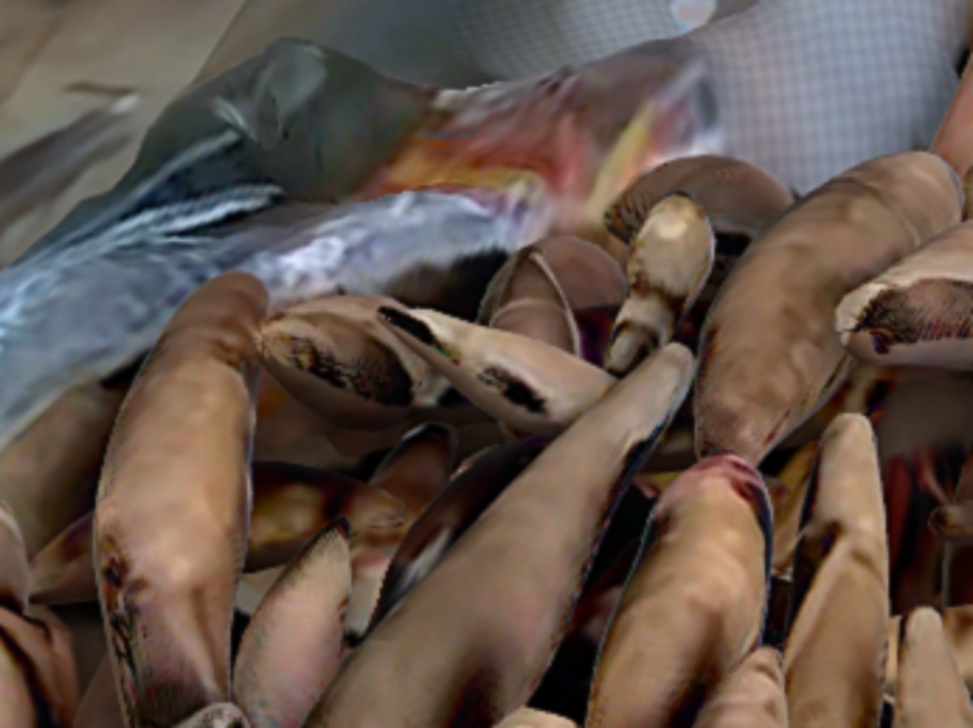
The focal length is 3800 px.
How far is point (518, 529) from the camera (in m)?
0.651
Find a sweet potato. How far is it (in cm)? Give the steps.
Location: (175, 487)
Edges: (95, 502), (249, 517)
Size in pixels = sqrt((249 - 95)^2 + (517 - 502)^2) = 155 px
Physical size ≈ 2.8 cm
Distance from the camera = focal length * physical size / size in pixels = 3800 * 2.8 / 155 = 68.6 cm
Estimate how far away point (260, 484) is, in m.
0.713
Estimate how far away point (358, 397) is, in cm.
72.3
